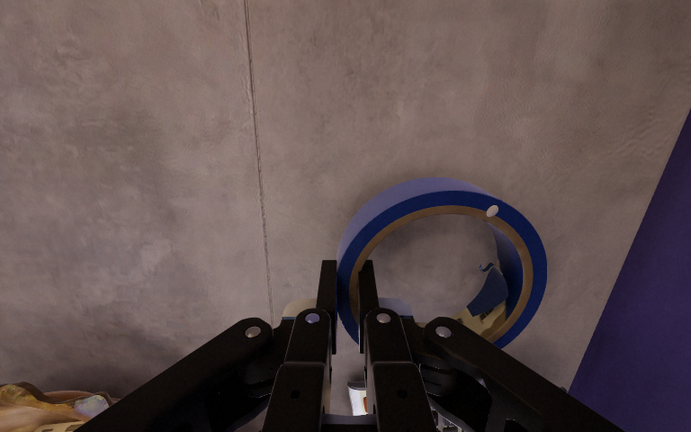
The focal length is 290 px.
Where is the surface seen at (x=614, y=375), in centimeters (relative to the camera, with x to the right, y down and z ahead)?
(20.3, 12.0, 21.9)

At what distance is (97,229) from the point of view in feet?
0.585

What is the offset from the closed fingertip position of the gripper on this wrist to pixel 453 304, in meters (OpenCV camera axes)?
(0.071, 0.029, 0.053)

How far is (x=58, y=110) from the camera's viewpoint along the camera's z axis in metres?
0.153

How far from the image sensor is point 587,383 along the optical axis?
24.4 cm

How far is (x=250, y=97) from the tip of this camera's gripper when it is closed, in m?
0.104

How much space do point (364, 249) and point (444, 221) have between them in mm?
71

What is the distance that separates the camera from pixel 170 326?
8.07 inches

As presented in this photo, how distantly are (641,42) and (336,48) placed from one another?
14.4 cm

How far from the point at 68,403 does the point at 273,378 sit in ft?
0.558

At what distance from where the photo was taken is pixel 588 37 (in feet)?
0.448

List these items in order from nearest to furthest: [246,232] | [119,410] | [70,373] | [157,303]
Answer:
[119,410]
[246,232]
[157,303]
[70,373]

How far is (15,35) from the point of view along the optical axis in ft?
0.461

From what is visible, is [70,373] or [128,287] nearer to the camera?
[128,287]

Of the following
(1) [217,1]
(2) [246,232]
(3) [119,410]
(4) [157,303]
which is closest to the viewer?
(3) [119,410]

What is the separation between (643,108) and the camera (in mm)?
147

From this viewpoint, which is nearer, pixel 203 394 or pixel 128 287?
pixel 203 394

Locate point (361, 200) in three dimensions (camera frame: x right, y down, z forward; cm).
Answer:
(0.9, -0.9, 16.8)

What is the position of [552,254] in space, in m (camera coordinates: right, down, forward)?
(0.128, 0.024, 0.179)

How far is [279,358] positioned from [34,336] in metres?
0.243

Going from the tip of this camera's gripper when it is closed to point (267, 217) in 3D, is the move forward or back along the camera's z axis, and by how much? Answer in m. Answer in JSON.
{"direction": "forward", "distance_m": 0.032}

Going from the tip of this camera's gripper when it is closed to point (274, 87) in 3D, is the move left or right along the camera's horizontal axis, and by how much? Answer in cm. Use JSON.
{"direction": "left", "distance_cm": 3.7}

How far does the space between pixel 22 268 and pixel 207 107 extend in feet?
0.561

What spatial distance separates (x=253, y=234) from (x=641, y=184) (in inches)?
8.83

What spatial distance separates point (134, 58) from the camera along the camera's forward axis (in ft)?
0.470

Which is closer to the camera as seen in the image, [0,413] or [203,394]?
[203,394]

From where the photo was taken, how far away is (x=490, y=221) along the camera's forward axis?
11.9 centimetres
